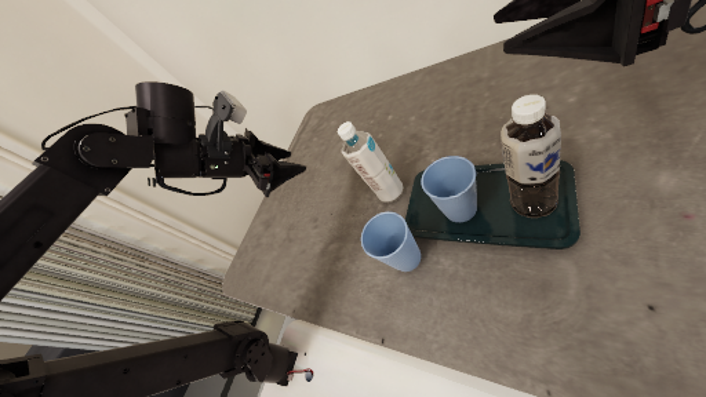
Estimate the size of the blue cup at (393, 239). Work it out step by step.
Physical size ≈ 11.1 cm
Opposite edges: (365, 225), (420, 253)
Apparent size = √((420 - 365)² + (253 - 225)²) = 62 px
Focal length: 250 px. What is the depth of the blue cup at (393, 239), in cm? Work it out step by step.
Distance from the camera = focal length · physical size / apparent size = 250 · 11.1 / 62 = 44.8 cm
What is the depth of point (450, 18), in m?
0.665
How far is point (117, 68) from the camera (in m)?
1.002
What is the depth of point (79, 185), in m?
0.256
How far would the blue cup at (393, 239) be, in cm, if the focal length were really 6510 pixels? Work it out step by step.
Distance from the camera = focal length · physical size / apparent size = 6510 · 11.1 / 62 = 1165.5 cm
